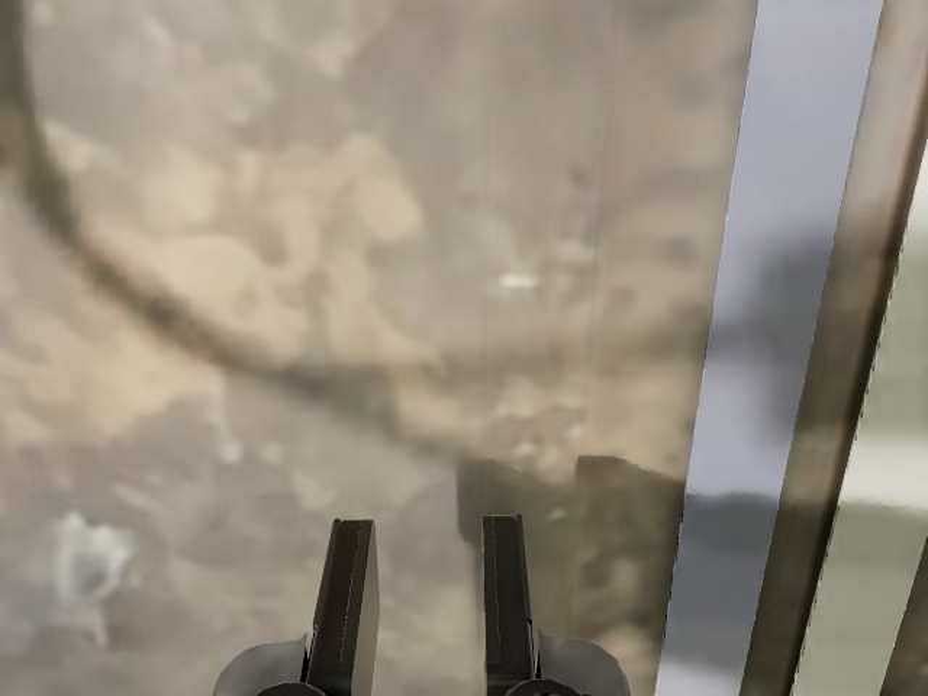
Input: so is the white strip at (770, 282) left of the tool tip or what
(yes/no)
Output: no
Input: Find the offset of point (802, 364) from the fingertip point, expressed in the gripper frame.
Output: 71 millimeters to the right, then 24 millimeters up, then 28 millimeters forward
Input: How far apart are the fingertips and point (685, 490)?
Output: 60 millimeters
Input: how far left right up down to get on point (237, 448)
Output: 41 millimeters to the left, then 3 millimeters up
Input: What's the approach distance from the fingertips to the white strip at (770, 282)?
Output: 28 millimeters
